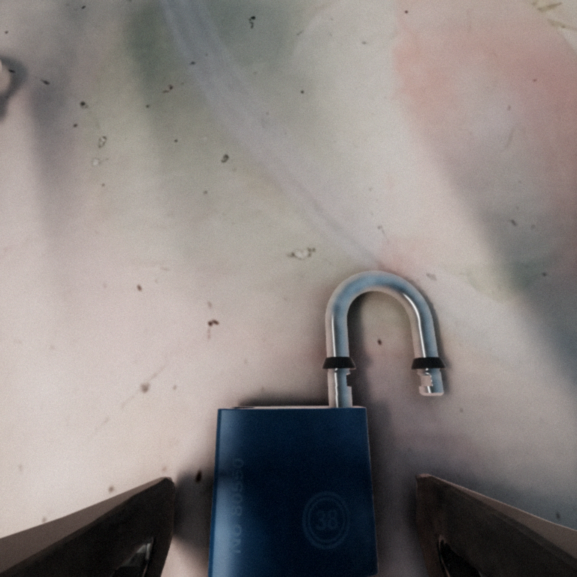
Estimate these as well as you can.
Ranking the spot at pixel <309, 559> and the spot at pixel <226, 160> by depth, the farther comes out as the spot at pixel <226, 160>.
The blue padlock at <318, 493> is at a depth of 70 mm.
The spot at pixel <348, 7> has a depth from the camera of 138 mm.
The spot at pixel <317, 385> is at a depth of 91 mm.
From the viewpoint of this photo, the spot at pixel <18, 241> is 108 mm away.
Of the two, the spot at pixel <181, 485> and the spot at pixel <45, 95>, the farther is the spot at pixel <45, 95>.
